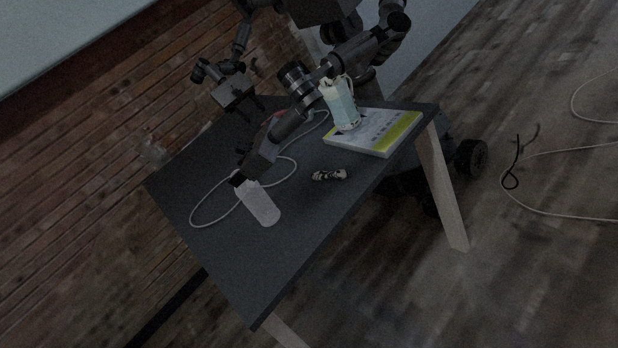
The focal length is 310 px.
depth at the light blue tumbler at (339, 100)	94.6 cm
the translucent bottle at (263, 210) farther than the spot at (357, 55) by	22.2 cm
the spot at (292, 158) depth estimate	109.8 cm
Euclidean distance the spot at (256, 299) to the spot at (347, 212)	30.7 cm
measured depth of the spot at (256, 299)	72.8 cm
the translucent bottle at (263, 210) to the light blue tumbler at (339, 100) dist	40.9 cm
the spot at (315, 124) distance from lens	119.9 cm
deeper object, the spot at (347, 212) vs the spot at (185, 197)	the spot at (185, 197)
